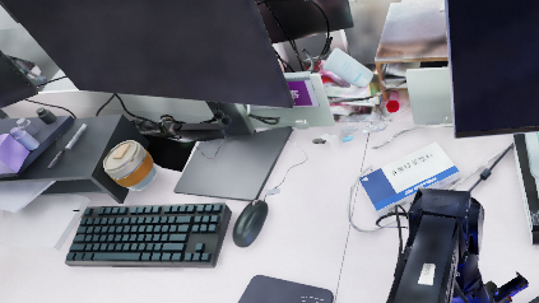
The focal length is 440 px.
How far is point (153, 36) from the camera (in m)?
0.745
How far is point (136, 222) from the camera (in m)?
0.964
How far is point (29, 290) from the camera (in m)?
0.953
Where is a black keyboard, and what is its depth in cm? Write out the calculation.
Location: (140, 245)
Opposite edges: (148, 205), (148, 267)
Apparent span = 267 - 205 = 62 px
Real span ≈ 13.6 cm
Depth = focal length * real span / apparent span = 440 * 13.6 / 62 = 96.5 cm
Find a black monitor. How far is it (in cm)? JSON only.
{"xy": [537, 73], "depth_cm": 61.3}
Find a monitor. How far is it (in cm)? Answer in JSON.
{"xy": [102, 18], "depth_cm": 75.7}
